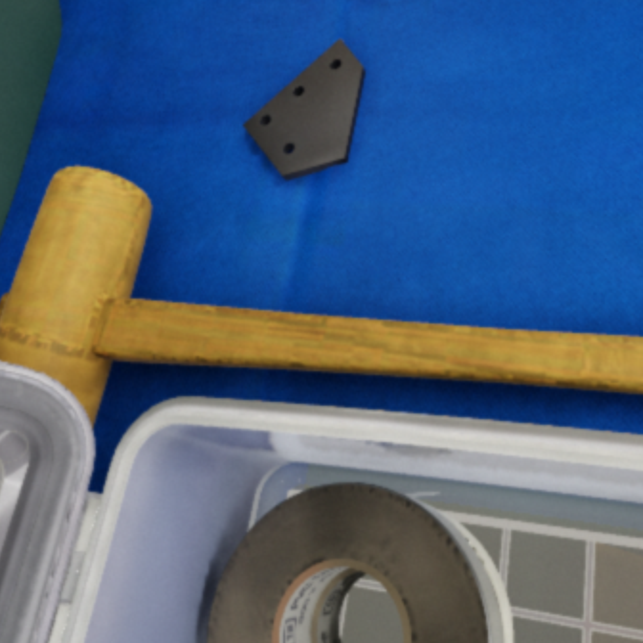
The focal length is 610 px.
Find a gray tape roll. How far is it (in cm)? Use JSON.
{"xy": [465, 632], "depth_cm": 14.3}
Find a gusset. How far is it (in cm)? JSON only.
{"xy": [324, 98], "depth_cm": 26.1}
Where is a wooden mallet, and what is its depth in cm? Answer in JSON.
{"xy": [60, 303], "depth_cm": 22.1}
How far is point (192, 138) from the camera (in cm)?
28.1
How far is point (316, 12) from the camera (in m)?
0.285
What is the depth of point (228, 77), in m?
0.288
